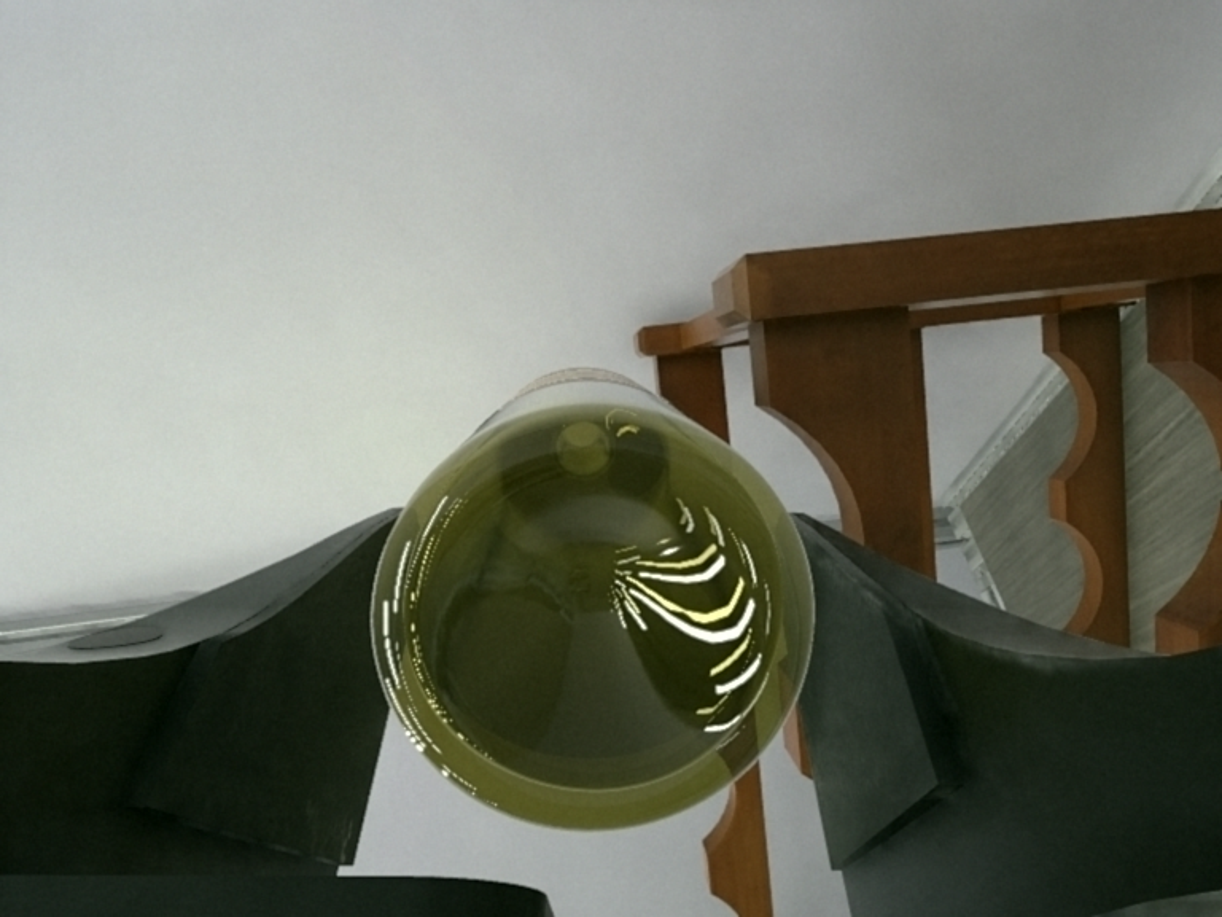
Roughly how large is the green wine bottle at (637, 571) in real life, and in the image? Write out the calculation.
True span: about 6.9 cm
Edges: (437, 772), (748, 461)
Apparent span = sqrt((748 - 437)^2 + (772 - 461)^2) = 440 px
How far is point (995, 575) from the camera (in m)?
0.54
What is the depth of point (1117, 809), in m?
0.05
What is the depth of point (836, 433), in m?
0.18
